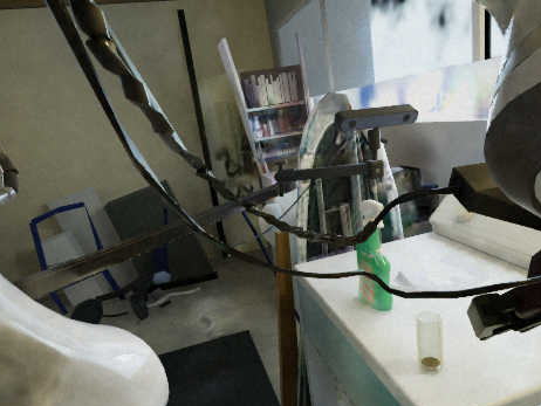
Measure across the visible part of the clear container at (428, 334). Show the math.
Actual size ≈ 10.7 cm
Edge pixels: (428, 311), (430, 372)
Size in pixels = √((430 - 428)² + (372 - 311)²) = 61 px
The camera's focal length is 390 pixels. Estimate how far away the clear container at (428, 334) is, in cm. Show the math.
Depth = focal length · actual size / size in pixels = 390 · 10.7 / 61 = 68.4 cm
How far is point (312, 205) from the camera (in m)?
1.310
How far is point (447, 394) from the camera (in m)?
0.639
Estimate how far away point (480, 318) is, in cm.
33.4
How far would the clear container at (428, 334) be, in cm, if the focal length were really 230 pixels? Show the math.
Depth = focal length · actual size / size in pixels = 230 · 10.7 / 61 = 40.3 cm
